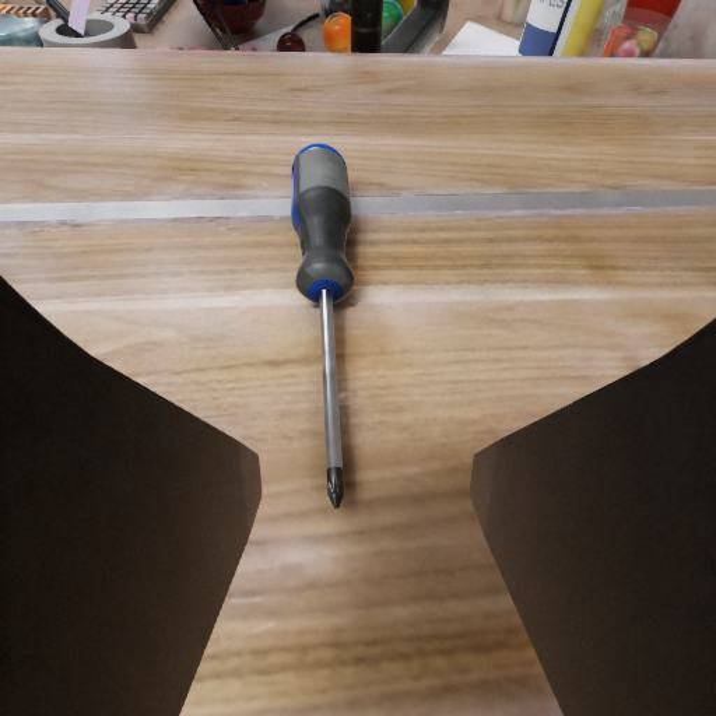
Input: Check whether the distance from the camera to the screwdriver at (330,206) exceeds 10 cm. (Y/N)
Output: Y
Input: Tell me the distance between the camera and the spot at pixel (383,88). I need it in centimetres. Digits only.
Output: 38.8
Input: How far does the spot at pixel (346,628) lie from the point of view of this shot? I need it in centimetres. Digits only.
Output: 14.0
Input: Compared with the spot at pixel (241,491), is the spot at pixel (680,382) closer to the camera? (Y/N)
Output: Y
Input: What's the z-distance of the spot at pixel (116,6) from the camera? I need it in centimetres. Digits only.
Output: 77.7
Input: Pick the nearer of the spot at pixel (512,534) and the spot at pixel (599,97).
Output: spot at pixel (512,534)
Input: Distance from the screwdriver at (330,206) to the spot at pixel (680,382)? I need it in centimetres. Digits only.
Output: 21.0
